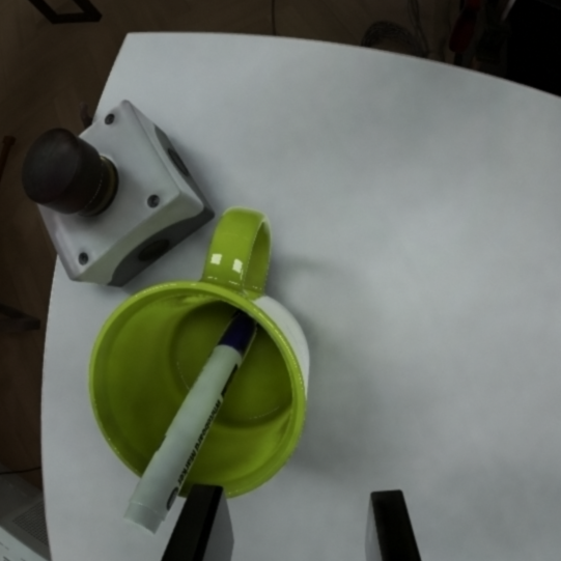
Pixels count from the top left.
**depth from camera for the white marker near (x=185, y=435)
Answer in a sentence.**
The photo places the white marker near (x=185, y=435) at a depth of 140 mm.

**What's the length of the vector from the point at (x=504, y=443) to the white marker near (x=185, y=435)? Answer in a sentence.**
The distance of the point at (x=504, y=443) from the white marker near (x=185, y=435) is about 201 mm.

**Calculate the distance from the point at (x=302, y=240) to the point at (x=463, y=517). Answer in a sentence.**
Going straight from the point at (x=302, y=240) to the point at (x=463, y=517) covers 218 mm.

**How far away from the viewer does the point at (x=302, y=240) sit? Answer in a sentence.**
The distance from the camera to the point at (x=302, y=240) comes out to 230 mm.

